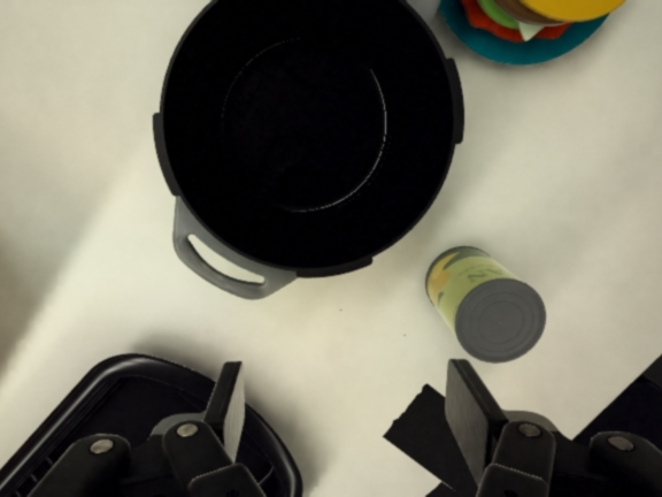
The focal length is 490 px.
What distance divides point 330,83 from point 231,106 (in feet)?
0.18

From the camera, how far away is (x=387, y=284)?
299 mm

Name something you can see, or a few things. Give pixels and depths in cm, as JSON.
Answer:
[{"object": "black pot", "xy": [292, 150], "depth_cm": 26.9}, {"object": "small can", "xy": [489, 290], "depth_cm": 23.8}, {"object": "burger tomato", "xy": [472, 17], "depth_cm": 24.5}]

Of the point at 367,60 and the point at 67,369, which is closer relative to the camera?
the point at 367,60

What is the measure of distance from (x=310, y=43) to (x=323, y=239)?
0.10 metres

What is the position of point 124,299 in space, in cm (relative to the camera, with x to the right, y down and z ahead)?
(-12.4, 3.1, 29.2)

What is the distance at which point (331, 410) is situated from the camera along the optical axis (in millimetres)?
319

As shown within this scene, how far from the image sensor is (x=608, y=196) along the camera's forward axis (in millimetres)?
293

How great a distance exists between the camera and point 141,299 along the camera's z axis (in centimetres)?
29.2

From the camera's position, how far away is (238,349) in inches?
11.99

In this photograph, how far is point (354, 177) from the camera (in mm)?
275

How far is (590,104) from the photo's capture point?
0.913ft

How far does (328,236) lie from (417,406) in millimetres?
146

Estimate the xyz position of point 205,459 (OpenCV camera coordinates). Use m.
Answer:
(-0.028, 0.046, 0.108)

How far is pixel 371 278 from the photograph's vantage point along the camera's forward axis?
29.8cm

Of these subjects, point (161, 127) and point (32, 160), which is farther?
point (32, 160)

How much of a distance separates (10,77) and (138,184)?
84mm

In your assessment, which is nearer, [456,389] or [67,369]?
[456,389]
